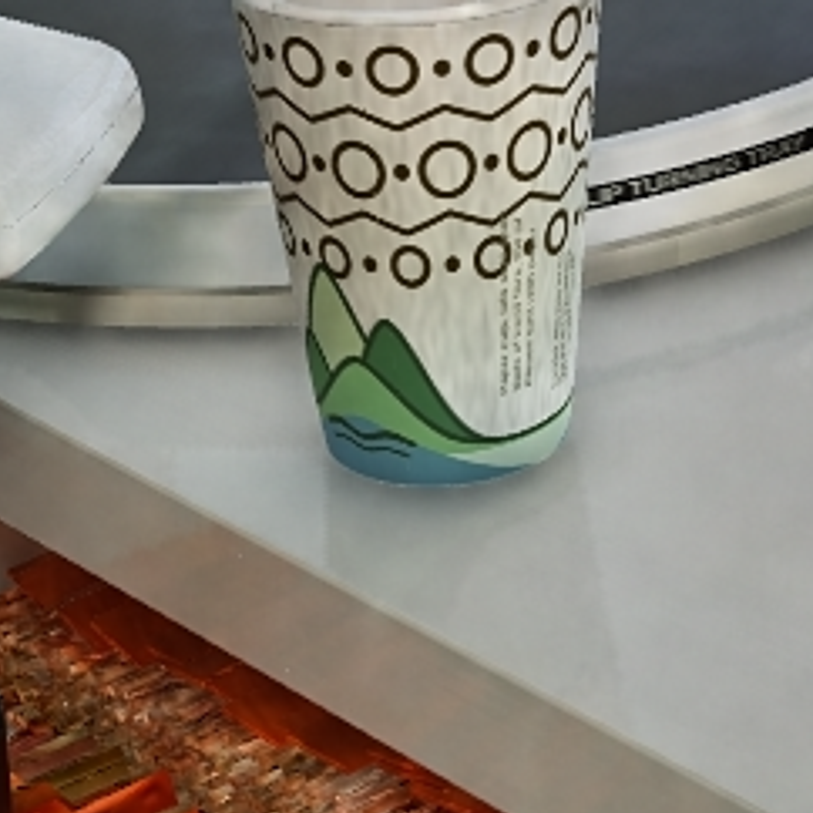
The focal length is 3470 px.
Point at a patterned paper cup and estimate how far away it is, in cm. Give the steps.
Pixel: (482, 310)
Endpoints: (282, 243), (583, 243)
Size in the image = 583 - 282 = 301 px
Physical size: about 6.9 cm
Distance = focal length * physical size / size in the image = 3470 * 6.9 / 301 = 79.5 cm
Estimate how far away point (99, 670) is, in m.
0.972
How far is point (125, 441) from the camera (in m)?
0.845
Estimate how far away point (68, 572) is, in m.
1.015
